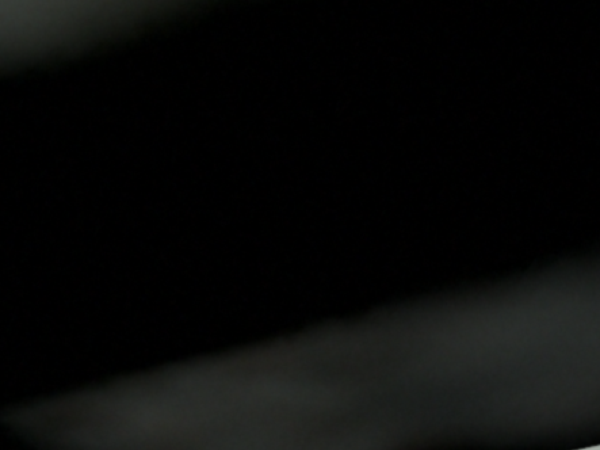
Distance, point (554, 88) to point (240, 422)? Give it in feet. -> 3.6
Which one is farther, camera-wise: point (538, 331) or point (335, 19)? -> point (538, 331)
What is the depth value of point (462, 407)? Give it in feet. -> 7.8
